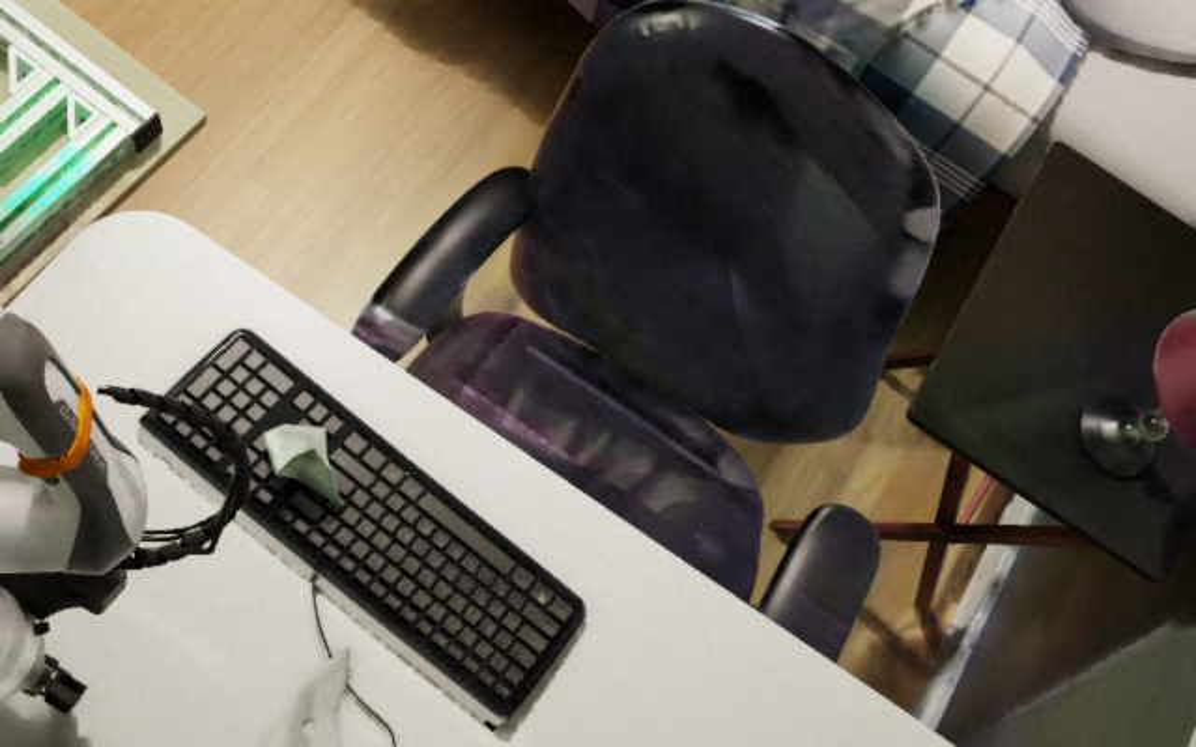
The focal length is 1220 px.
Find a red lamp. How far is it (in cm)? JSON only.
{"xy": [1114, 419], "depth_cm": 146.2}
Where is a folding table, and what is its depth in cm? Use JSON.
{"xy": [998, 361], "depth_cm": 148.8}
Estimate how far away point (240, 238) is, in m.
2.035
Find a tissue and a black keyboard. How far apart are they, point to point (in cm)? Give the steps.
Tissue: pixel (298, 452), depth: about 113.9 cm
Black keyboard: pixel (455, 564), depth: about 119.1 cm
Offset in the image plane: about 18.1 cm
Depth offset = 119.1 - 113.9 = 5.2 cm
Distance = sqrt(offset in the image plane^2 + depth offset^2) = sqrt(18.1^2 + 5.2^2) = 18.8 cm
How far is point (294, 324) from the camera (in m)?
1.257
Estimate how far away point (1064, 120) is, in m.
1.701
